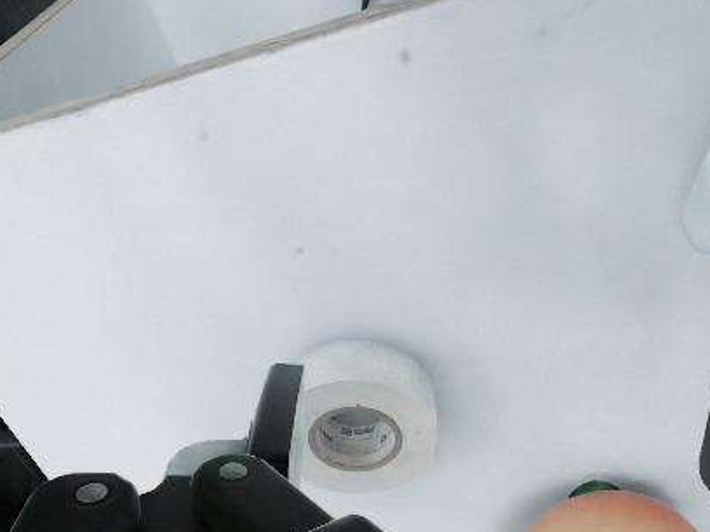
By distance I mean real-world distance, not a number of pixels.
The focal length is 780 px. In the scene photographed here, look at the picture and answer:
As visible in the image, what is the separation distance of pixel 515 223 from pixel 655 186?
0.040m

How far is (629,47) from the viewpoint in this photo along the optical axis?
0.668ft

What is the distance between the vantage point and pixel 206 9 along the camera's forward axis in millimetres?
497

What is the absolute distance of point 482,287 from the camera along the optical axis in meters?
0.245

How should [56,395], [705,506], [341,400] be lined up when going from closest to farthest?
[341,400], [56,395], [705,506]

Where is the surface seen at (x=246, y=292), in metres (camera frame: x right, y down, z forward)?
(-0.035, 0.009, 0.248)

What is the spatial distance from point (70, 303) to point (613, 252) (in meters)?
0.172

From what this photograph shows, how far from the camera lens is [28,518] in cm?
9.6

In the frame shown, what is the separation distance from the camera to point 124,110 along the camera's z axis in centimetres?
21.5

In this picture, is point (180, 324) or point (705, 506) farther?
point (705, 506)

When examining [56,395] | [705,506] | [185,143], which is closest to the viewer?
[185,143]

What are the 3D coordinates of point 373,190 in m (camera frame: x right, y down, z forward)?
(0.005, -0.022, 0.227)

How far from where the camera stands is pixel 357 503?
0.989ft

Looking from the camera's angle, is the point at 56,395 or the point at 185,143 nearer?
the point at 185,143

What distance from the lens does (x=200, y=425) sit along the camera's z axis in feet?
0.919

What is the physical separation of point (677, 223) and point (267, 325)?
13.0 cm

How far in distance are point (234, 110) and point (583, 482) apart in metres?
0.189

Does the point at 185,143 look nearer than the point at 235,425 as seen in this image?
Yes

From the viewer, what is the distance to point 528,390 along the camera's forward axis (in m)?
0.268

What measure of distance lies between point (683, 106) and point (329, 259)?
0.353ft

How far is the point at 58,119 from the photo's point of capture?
217mm

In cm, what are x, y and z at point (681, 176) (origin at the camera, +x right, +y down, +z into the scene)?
(9.2, -2.5, 22.3)

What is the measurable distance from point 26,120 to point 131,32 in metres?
0.252
